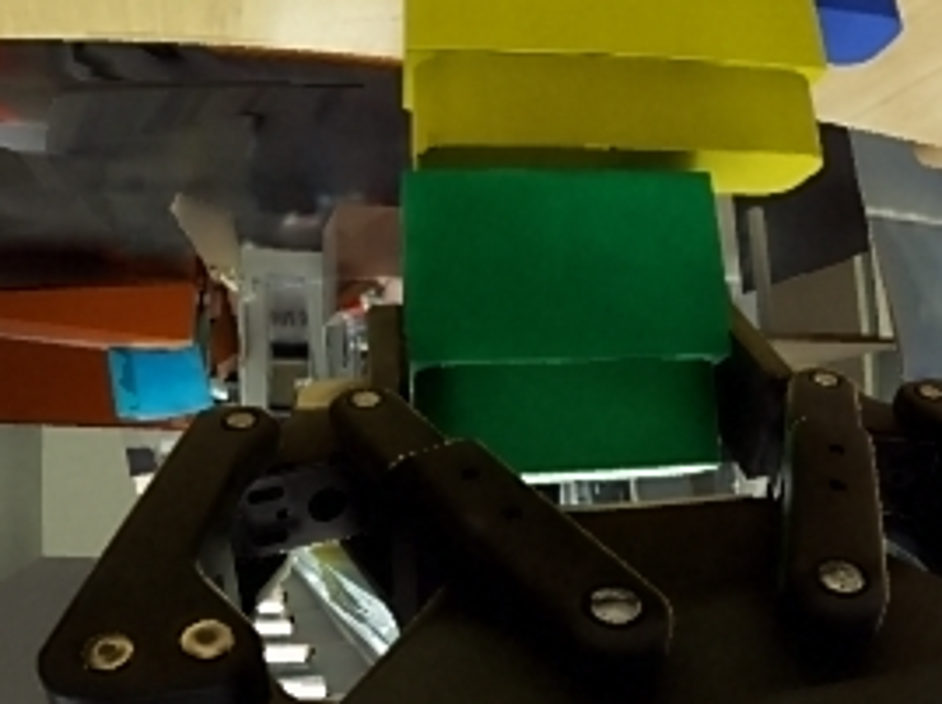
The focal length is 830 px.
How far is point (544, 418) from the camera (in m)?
0.148
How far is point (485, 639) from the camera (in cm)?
8.0
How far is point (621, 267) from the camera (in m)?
0.154
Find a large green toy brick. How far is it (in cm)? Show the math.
Location: (593, 373)
Edge pixels: (407, 325), (731, 325)
Apparent size = 731 - 407 = 324 px
Physical size ≈ 6.2 cm
Distance = focal length · physical size / apparent size = 830 · 6.2 / 324 = 15.9 cm
